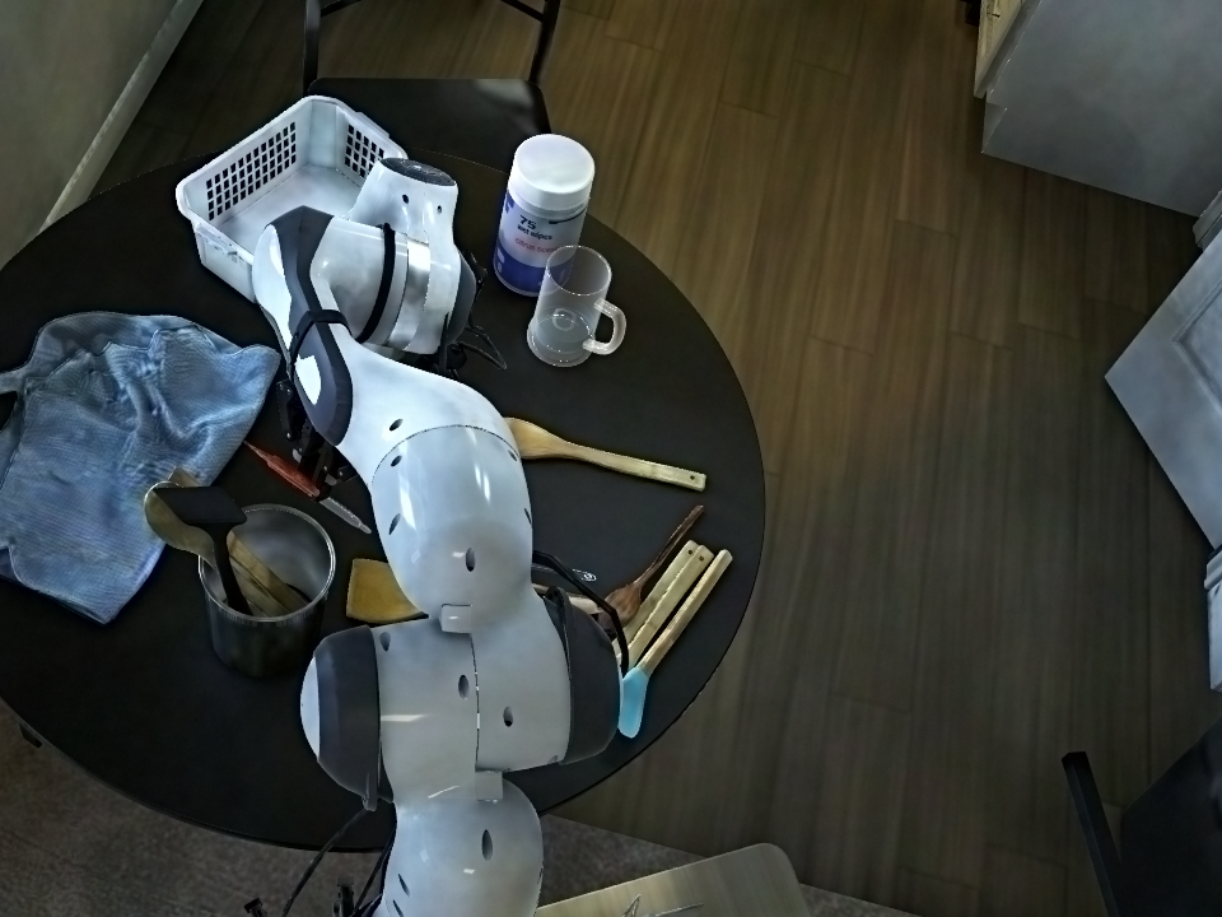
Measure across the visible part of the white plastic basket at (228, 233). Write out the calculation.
Real size ≈ 30.2 cm
Opposite edges: (201, 259), (359, 112)
Size in the image = √((359 − 201)² + (259 − 112)²) = 216 px
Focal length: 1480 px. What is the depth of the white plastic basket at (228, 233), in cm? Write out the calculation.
Depth = focal length × real size / size in the image = 1480 × 30.2 / 216 = 206.9 cm
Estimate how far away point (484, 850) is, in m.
0.963
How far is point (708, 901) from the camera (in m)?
1.660
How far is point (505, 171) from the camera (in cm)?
258.4
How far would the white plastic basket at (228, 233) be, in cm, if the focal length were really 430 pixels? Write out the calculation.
Depth = focal length × real size / size in the image = 430 × 30.2 / 216 = 60.1 cm
